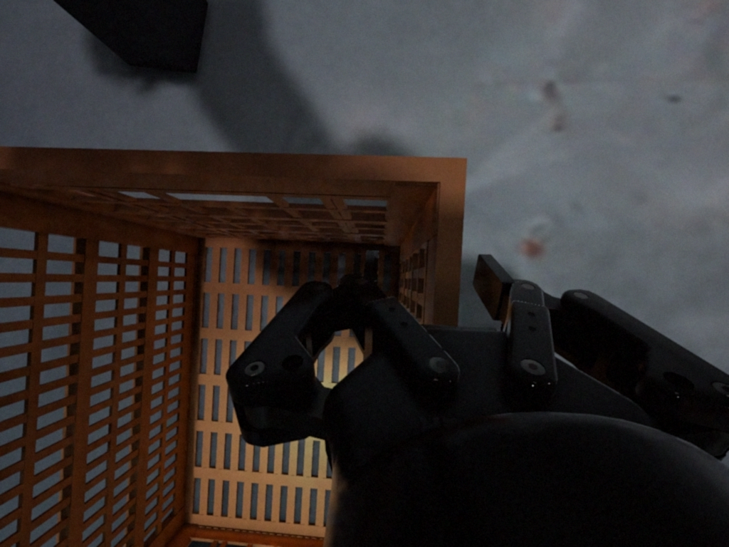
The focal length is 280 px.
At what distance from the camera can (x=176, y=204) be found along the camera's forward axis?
23.2 cm

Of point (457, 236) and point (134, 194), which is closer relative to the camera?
point (457, 236)

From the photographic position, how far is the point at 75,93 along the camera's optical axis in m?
0.458

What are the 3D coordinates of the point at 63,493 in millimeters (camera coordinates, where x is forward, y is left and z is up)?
(267, 285, -208)

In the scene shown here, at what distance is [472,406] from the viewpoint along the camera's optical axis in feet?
0.233

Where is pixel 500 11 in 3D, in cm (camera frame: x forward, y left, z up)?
(42.4, -20.5, 39.3)

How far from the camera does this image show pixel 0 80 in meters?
0.466

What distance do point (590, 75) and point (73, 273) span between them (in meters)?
0.692

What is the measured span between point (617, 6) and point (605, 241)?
0.348m

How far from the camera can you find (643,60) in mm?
411

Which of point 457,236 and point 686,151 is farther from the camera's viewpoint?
point 686,151

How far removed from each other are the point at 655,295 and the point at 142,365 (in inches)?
27.26

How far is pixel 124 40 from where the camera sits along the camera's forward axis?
39.8 centimetres

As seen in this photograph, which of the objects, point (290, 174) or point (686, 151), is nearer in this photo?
point (290, 174)

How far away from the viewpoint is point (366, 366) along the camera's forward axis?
0.083 metres

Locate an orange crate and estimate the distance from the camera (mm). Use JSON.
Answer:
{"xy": [404, 231], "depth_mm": 296}

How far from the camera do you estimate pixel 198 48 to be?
1.450 ft

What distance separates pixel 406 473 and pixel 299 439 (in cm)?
5.7
